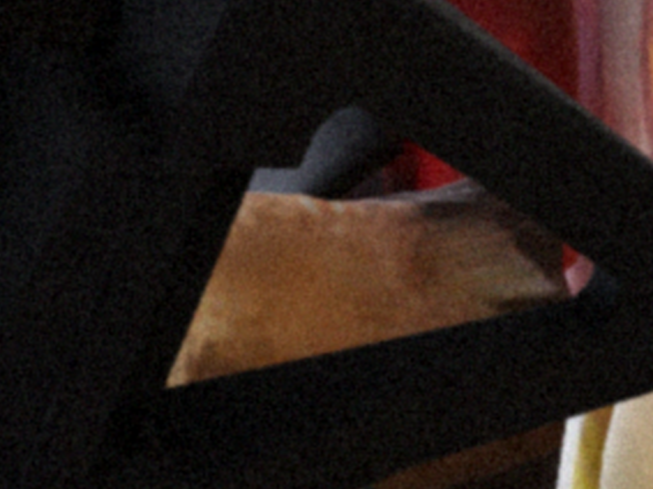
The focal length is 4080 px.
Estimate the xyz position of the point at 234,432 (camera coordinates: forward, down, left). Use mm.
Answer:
(349, 16, 8)

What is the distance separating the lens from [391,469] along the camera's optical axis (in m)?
0.36

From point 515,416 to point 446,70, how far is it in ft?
0.14

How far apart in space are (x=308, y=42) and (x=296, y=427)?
43 mm

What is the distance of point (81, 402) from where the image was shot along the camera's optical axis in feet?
1.07

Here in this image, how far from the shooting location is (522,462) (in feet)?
2.79

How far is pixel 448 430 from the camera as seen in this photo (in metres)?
0.36

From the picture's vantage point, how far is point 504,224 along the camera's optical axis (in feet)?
2.76

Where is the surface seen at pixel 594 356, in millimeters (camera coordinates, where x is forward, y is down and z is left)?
(367, 10, -24)

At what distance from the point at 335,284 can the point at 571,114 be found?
0.46m

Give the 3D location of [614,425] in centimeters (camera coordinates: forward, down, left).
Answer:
(46.8, 2.1, -3.3)

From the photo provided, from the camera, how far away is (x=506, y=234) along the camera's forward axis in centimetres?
83.9

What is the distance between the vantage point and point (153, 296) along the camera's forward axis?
32.4cm

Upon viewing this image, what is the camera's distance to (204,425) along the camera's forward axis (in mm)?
350

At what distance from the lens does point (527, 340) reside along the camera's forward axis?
364mm
